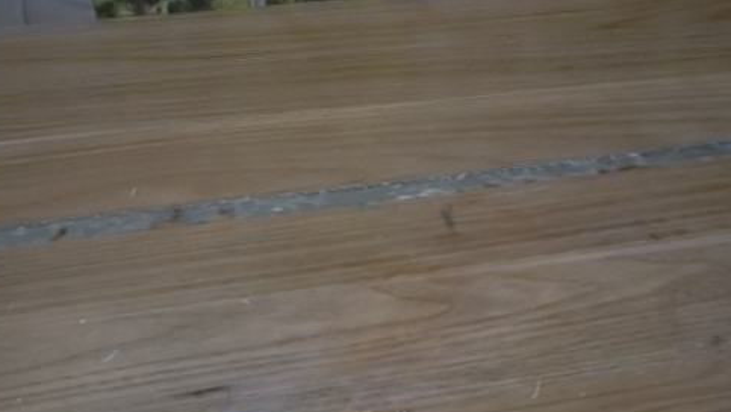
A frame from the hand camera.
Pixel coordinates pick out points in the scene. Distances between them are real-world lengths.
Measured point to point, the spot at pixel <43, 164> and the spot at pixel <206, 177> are 9.5 centimeters apart.
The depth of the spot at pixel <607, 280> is 51.4 centimeters.
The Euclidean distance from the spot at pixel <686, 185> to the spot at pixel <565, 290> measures 12.1 centimeters.
